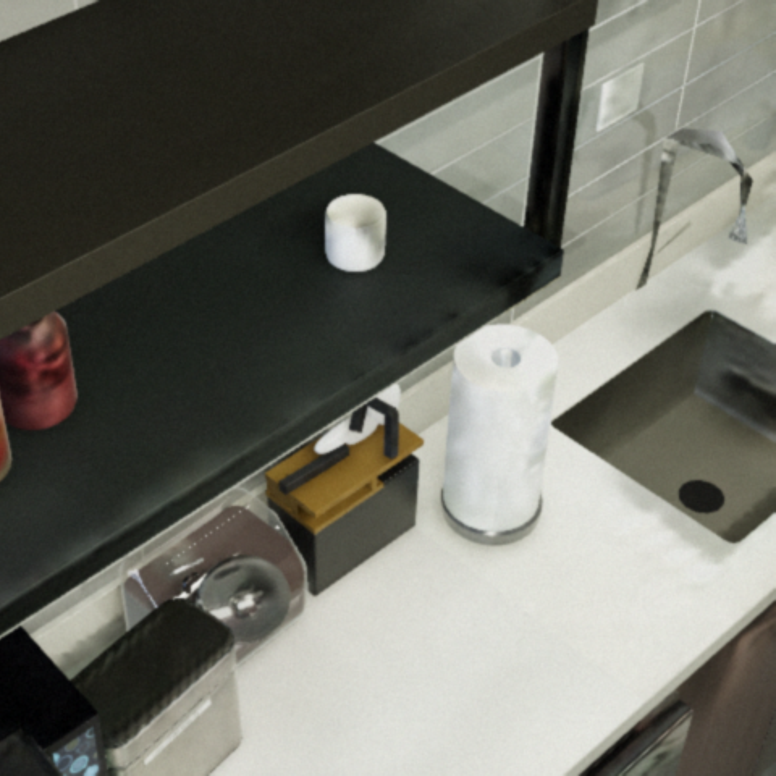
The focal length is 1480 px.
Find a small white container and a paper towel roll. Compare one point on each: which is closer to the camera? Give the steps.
Small white container: pixel (359, 217), depth ~ 175.2 cm
Paper towel roll: pixel (511, 401), depth ~ 210.6 cm
Comparison: 175.2 < 210.6
Answer: small white container
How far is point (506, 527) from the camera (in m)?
2.286
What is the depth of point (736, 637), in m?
2.292
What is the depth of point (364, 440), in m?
2.217
